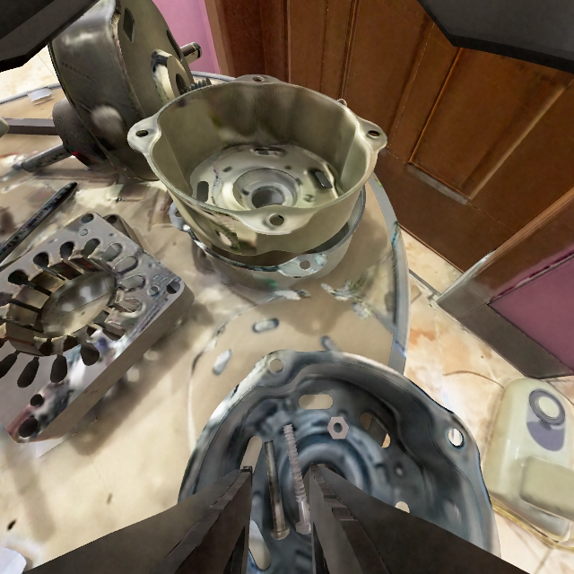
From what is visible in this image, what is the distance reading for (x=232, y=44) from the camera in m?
0.675

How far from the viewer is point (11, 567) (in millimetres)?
87

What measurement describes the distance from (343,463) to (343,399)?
22 millimetres

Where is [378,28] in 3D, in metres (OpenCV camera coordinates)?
(0.175, -0.492, 0.478)

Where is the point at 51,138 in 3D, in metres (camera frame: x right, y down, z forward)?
(-0.182, -0.115, 0.194)

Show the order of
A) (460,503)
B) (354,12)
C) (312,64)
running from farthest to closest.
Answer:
(312,64) → (354,12) → (460,503)

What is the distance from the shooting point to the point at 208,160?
0.431 feet

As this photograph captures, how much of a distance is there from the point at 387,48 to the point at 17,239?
2.146ft

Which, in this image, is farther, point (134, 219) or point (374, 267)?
point (134, 219)

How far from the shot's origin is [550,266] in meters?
0.378

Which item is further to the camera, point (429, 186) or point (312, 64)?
point (312, 64)

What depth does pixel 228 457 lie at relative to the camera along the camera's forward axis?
0.322ft

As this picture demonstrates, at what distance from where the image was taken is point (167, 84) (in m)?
0.120

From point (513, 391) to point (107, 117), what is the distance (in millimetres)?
715

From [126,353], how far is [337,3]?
740 millimetres

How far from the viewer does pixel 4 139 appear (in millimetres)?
196

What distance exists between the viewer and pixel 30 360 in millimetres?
95

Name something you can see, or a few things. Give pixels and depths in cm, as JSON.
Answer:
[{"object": "square stator plate", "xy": [54, 382], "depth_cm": 9.2}, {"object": "screwdriver", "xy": [53, 201], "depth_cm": 15.7}, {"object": "grey bolt", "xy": [289, 431], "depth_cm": 9.6}, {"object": "olive metal housing", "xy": [210, 128], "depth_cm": 12.6}]
